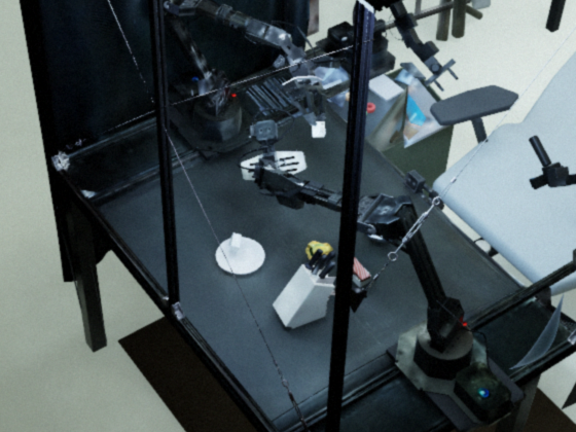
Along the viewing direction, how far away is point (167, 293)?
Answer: 2.81 m
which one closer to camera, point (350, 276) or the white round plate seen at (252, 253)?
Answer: point (350, 276)
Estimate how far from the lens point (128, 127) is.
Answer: 3.25 m
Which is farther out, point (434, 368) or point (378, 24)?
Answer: point (378, 24)
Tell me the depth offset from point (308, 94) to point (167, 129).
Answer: -0.46 m
